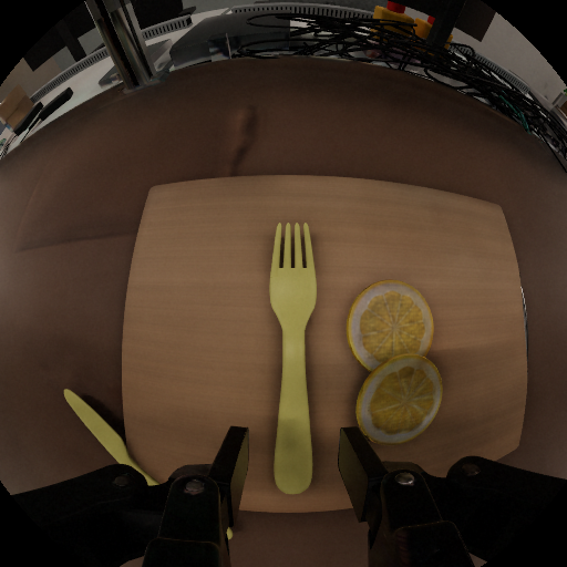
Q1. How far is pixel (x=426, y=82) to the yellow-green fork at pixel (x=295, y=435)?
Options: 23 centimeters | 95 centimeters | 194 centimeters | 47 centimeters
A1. 47 centimeters

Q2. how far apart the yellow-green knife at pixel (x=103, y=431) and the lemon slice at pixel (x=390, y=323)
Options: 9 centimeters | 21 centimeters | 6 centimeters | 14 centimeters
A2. 21 centimeters

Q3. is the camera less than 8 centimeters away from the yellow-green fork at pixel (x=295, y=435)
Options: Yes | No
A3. No

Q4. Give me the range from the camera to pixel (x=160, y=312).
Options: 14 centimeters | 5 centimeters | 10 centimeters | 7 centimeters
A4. 14 centimeters

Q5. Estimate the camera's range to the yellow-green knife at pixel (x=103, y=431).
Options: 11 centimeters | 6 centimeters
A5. 11 centimeters

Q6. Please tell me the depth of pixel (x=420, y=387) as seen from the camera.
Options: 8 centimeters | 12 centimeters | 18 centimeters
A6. 12 centimeters

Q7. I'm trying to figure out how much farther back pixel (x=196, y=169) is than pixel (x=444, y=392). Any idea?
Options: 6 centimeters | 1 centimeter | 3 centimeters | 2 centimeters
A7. 6 centimeters

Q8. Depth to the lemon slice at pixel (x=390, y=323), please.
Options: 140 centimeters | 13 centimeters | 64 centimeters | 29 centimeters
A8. 13 centimeters

